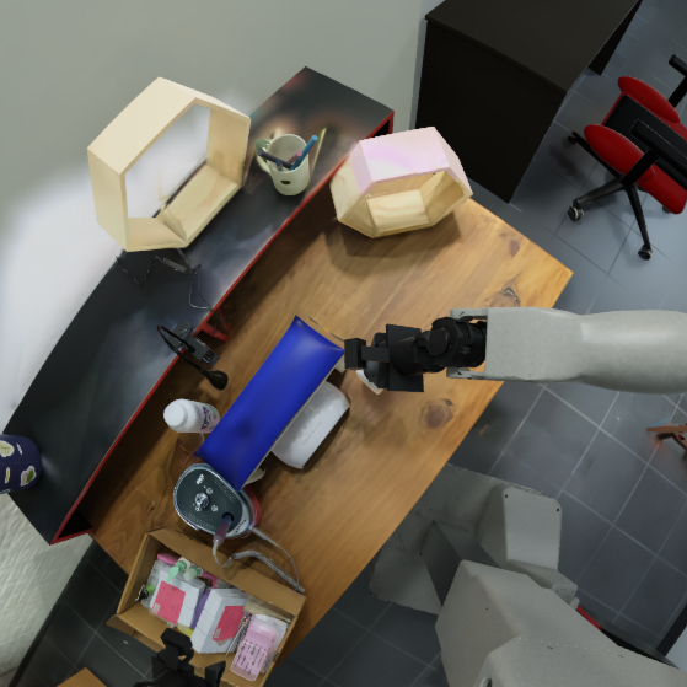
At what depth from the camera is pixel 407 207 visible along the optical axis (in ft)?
3.174

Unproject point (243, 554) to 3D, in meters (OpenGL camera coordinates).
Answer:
(-0.198, -0.410, -0.805)

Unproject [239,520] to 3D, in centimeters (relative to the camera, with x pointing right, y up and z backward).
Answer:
(-20.3, -33.7, -80.8)

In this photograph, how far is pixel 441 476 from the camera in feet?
4.520

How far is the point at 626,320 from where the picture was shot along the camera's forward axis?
1.503 feet

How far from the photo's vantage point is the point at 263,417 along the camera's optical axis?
2.481 ft

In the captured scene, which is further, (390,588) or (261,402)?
(390,588)

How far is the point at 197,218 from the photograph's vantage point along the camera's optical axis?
0.823 metres

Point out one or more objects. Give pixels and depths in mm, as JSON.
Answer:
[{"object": "blue cushion stand", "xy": [264, 422], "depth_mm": 755}, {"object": "white cotton pad pack", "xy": [226, 601], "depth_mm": 763}, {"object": "black gooseneck lamp", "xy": [219, 384], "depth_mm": 614}, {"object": "polygonal wooden box", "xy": [406, 213], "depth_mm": 966}, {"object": "office chair", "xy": [669, 168], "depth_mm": 1309}, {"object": "hexagonal shelf", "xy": [156, 103], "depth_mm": 585}]

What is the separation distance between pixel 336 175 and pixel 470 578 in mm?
795

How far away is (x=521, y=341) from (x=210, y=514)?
0.645 meters

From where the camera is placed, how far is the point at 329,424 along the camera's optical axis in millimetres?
842

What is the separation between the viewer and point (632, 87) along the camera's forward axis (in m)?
1.381

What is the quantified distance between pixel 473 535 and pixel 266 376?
38.10 inches

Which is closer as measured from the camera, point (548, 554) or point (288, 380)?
point (288, 380)

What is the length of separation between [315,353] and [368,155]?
359 millimetres

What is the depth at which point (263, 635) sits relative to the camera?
0.782 meters
